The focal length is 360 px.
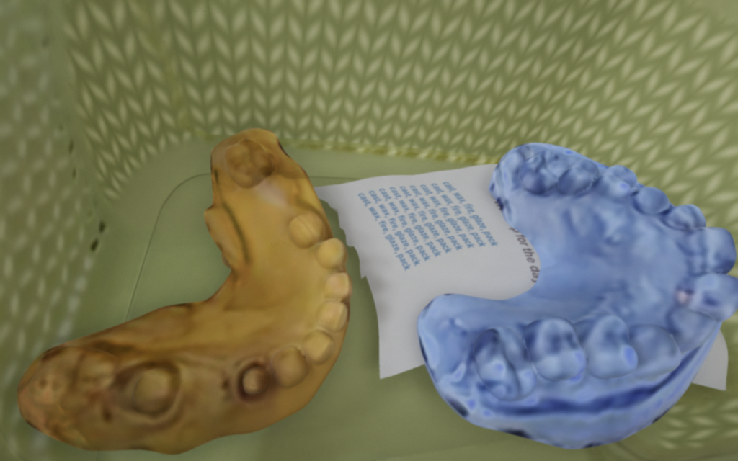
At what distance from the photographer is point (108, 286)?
0.09 m

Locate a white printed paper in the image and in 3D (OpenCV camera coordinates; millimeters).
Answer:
(456, 209), at (25, -6, 104)

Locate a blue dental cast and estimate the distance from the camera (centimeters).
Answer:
(573, 362), 5.7 centimeters

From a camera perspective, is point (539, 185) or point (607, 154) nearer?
point (539, 185)

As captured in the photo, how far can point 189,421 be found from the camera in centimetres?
6.5

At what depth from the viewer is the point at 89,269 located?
88mm

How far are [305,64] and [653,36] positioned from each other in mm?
101

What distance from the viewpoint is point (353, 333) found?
10.1 cm

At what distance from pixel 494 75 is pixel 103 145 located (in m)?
0.11

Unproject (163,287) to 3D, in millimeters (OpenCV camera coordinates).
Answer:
(-54, 15, 96)

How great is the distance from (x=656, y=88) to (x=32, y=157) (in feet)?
0.53

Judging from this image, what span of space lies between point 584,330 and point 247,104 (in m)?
0.11

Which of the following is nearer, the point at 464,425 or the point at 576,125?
the point at 464,425

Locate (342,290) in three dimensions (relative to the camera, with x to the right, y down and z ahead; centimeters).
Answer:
(-0.5, 1.2, 7.1)

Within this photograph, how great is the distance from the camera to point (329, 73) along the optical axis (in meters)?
0.11

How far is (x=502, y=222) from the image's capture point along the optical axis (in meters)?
0.10

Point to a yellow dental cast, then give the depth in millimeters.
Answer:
(159, 378), 63 millimeters

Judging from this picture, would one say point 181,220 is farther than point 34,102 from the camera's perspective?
Yes

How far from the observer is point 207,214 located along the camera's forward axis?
87 millimetres

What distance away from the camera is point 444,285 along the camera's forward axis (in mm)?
86
